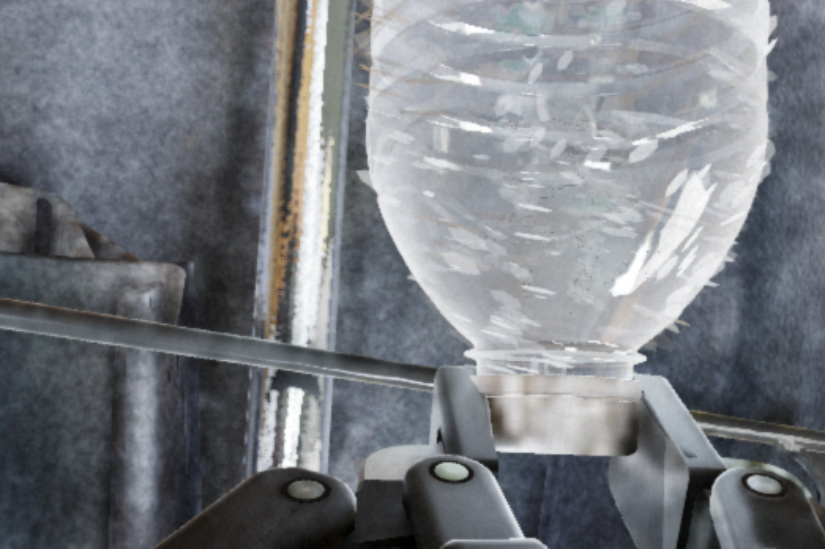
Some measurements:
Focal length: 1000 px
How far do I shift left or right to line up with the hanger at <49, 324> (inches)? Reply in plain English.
Roughly 4.0 inches to the left for the hanger at <49, 324>.
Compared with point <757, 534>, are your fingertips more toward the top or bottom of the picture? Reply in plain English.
The fingertips are nearer the top of the picture than point <757, 534>.
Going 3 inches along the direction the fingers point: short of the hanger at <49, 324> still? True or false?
False
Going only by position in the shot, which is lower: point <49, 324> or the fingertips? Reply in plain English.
The fingertips are lower in the shot.
